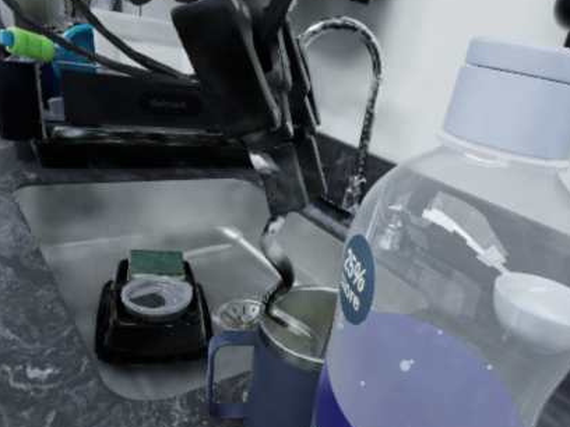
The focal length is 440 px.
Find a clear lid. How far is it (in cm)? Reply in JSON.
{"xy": [155, 295], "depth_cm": 60.1}
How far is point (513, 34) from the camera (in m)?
0.572
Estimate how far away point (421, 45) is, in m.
0.681
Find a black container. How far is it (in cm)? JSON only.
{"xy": [134, 346], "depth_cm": 56.1}
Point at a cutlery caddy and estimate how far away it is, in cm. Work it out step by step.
Position in the image: (16, 109)
Endpoints: (7, 60), (17, 140)
Size in pixels = √((17 − 7)² + (140 − 60)²) = 81 px
Real size ≈ 11.6 cm
Distance = focal length × real size ÷ size in pixels = 440 × 11.6 ÷ 81 = 63.0 cm
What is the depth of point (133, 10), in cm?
154.8
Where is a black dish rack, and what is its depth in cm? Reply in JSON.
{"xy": [182, 105], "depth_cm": 79.4}
